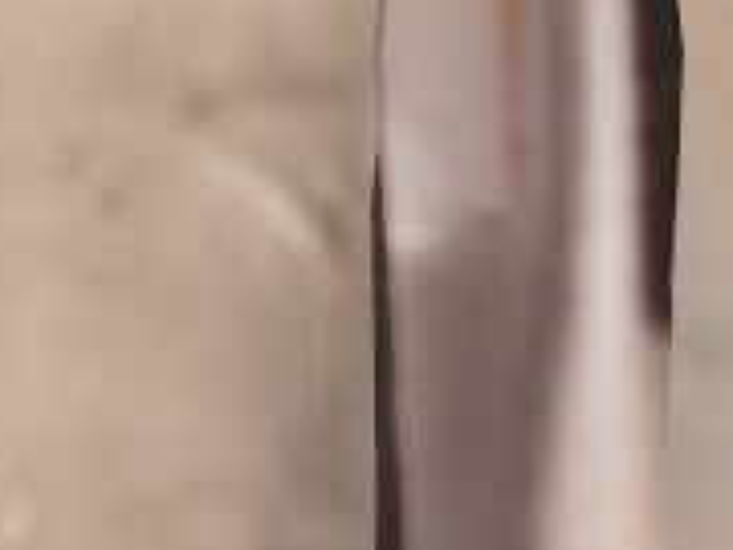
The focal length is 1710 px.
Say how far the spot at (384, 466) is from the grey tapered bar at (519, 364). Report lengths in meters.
0.044 metres
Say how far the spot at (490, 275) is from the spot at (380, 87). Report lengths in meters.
0.014 metres
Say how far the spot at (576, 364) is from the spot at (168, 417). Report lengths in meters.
0.067 metres
